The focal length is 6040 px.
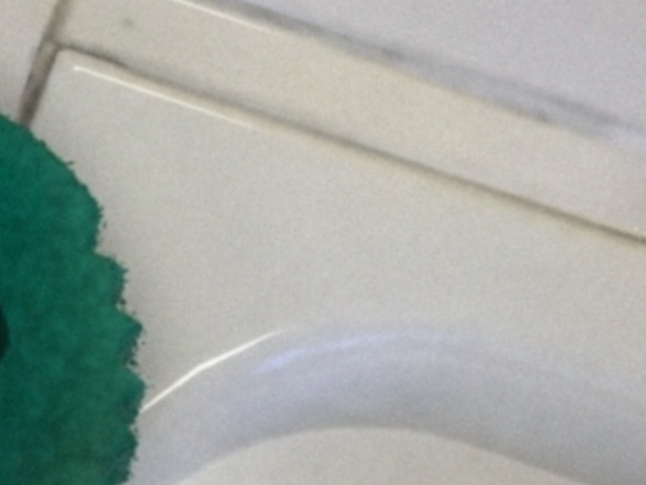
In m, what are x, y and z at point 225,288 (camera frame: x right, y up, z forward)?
(-0.017, -0.008, 1.064)

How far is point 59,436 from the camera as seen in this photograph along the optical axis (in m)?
1.019

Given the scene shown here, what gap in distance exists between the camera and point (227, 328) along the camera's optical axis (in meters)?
1.062

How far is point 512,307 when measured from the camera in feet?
3.500

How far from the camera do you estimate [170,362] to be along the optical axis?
1060 mm

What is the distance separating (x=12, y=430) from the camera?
1018 mm

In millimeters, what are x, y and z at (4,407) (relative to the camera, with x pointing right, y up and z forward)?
(-54, -28, 1019)

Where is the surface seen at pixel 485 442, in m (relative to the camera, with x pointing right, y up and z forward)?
(0.029, -0.036, 1.079)

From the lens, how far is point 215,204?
1067 mm

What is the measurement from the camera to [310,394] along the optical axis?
3.503 feet

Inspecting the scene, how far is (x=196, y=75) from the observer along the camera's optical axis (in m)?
1.072

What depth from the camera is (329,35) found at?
107.6 centimetres
